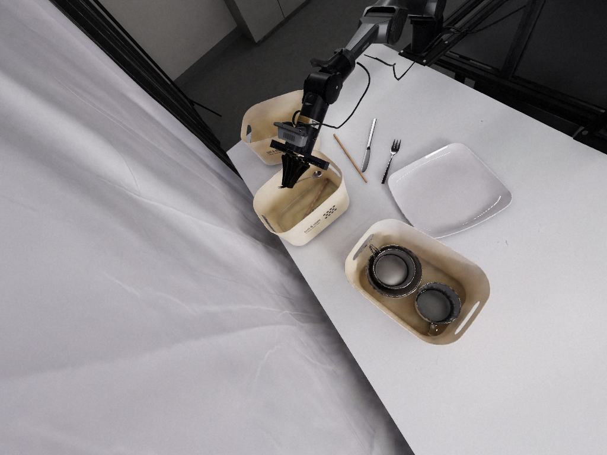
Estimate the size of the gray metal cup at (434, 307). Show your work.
True size ~ 8.8 cm
Edge pixels: (419, 315), (458, 296)
Size in pixels = sqrt((458 - 419)**2 + (315 - 296)**2) = 43 px
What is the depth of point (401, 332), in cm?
57.1
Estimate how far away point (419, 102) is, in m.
0.785
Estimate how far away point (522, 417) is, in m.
0.453
